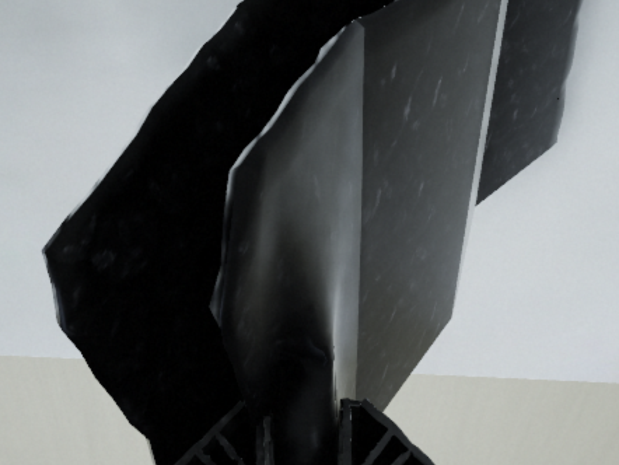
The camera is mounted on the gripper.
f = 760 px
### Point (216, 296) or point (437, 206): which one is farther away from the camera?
point (437, 206)

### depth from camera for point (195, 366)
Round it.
around 13 centimetres

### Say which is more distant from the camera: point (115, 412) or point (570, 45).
point (115, 412)

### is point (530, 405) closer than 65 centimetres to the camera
no

